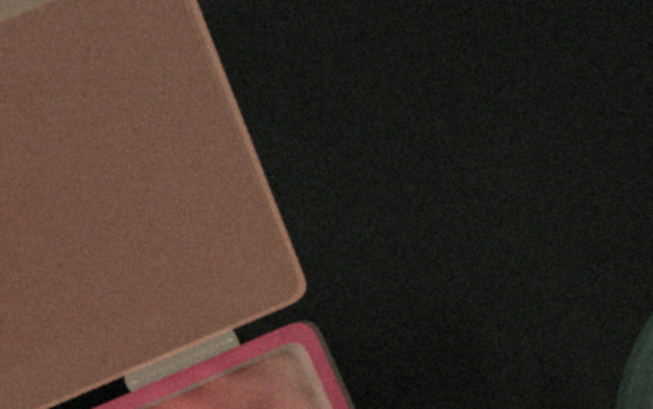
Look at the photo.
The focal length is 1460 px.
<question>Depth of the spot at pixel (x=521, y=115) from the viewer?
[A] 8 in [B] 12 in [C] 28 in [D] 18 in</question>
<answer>B</answer>
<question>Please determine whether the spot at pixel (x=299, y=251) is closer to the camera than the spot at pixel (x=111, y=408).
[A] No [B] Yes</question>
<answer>A</answer>
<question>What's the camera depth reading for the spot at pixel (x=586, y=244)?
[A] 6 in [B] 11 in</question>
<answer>B</answer>
